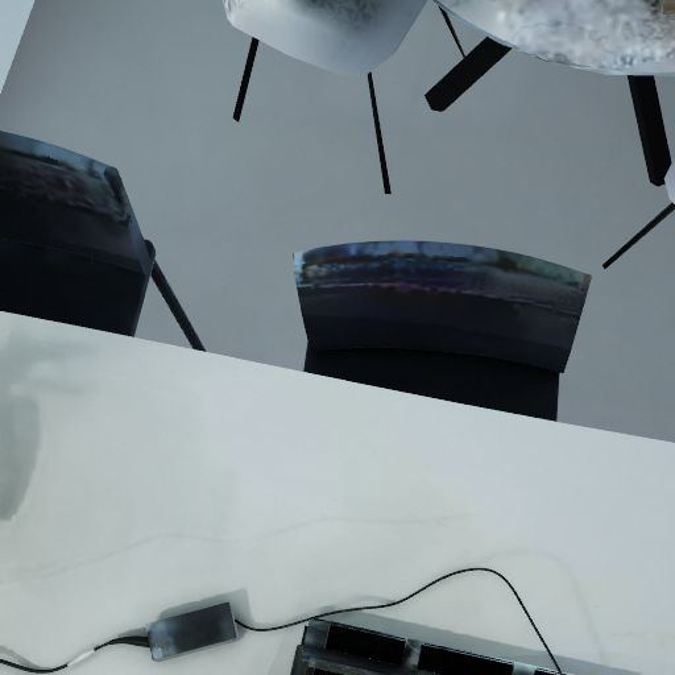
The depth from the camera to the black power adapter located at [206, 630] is 1.5 m.
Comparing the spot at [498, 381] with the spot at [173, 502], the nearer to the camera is the spot at [173, 502].
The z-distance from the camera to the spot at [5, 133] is 1.7 m.
